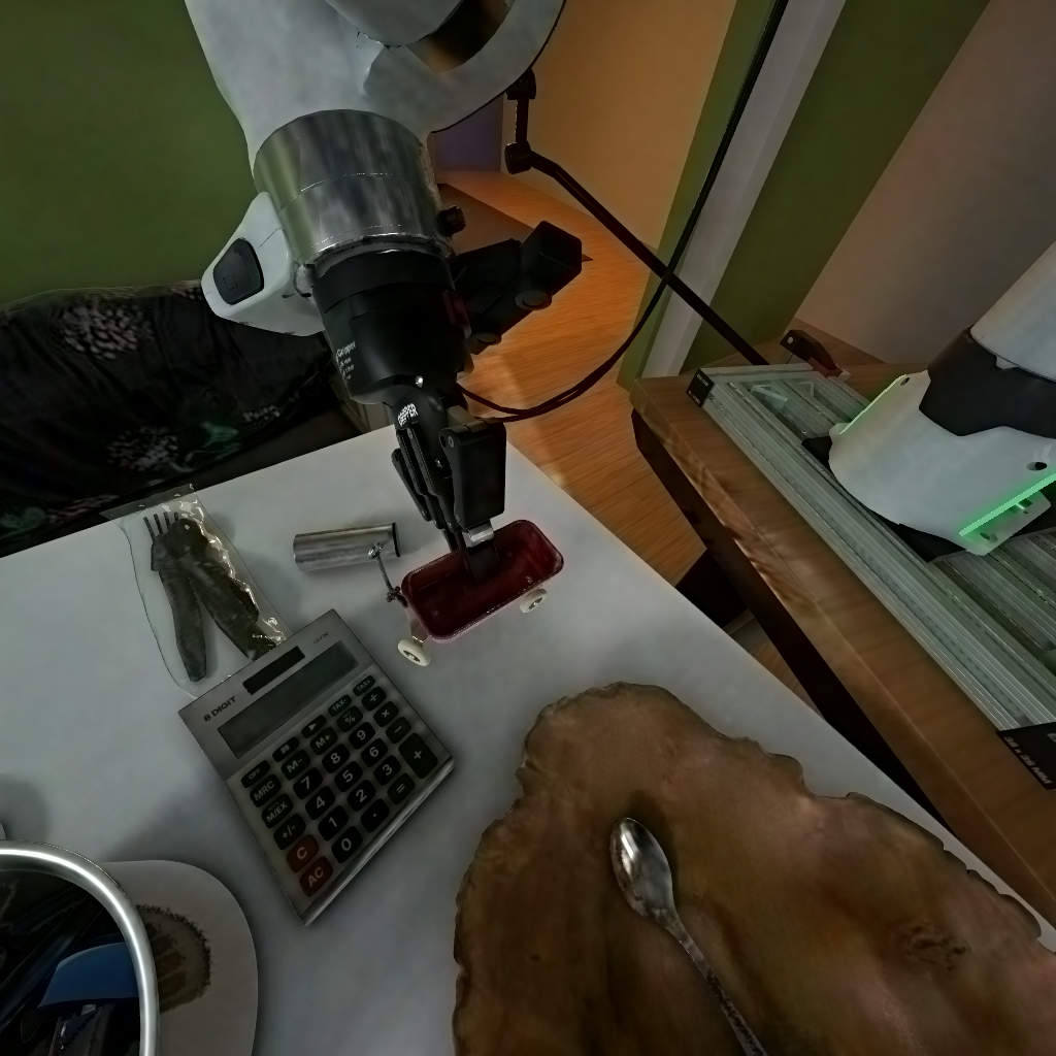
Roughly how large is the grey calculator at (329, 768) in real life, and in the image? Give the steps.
Physical size ~ 14.2 cm
Endpoints: (256, 659), (381, 845)
Size in pixels = sqrt((381 - 256)**2 + (845 - 659)**2) = 224 px
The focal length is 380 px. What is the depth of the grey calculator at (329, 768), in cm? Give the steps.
Depth = focal length * physical size / size in pixels = 380 * 14.2 / 224 = 24.1 cm
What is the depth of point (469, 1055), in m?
0.15
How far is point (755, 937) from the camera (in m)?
0.21
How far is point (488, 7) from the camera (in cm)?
14.1
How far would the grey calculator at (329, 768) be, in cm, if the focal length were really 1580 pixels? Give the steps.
Depth = focal length * physical size / size in pixels = 1580 * 14.2 / 224 = 100.2 cm
